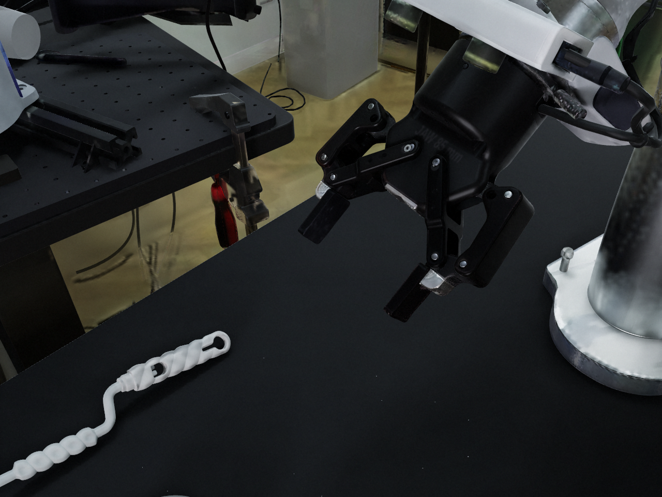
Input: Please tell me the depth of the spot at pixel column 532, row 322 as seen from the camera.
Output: Depth: 637 mm.
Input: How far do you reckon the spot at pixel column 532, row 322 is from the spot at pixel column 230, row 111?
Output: Around 371 mm.
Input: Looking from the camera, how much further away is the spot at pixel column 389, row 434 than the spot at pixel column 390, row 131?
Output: Looks like 100 mm.
